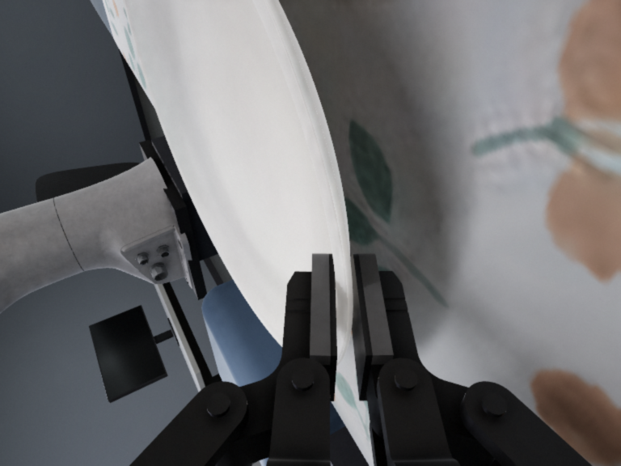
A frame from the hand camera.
The distance separating the surface at x=237, y=20 and the surface at x=231, y=86 is roughly 34 millimeters.
The estimated distance from the surface at x=291, y=382 to the surface at x=142, y=273 is 624 millimeters.
Of the surface at x=291, y=382 and the surface at x=237, y=20, the camera is farther from the surface at x=237, y=20.
